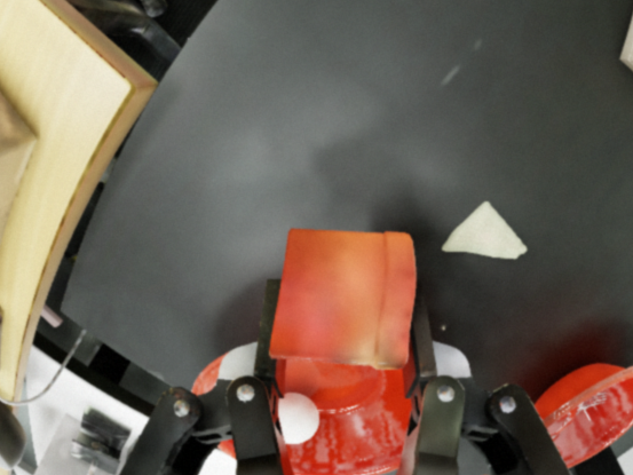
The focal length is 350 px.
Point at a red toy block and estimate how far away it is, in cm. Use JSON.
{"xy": [366, 285], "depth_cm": 11.0}
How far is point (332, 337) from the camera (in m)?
0.10
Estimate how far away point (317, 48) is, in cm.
14.7
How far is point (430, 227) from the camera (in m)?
0.19
